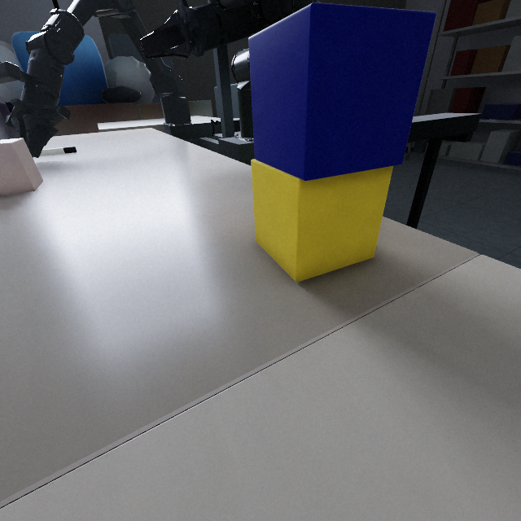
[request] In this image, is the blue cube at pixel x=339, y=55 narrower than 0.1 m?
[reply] Yep
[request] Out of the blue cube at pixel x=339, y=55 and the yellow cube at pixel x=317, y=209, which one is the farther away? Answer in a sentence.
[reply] I think the yellow cube.
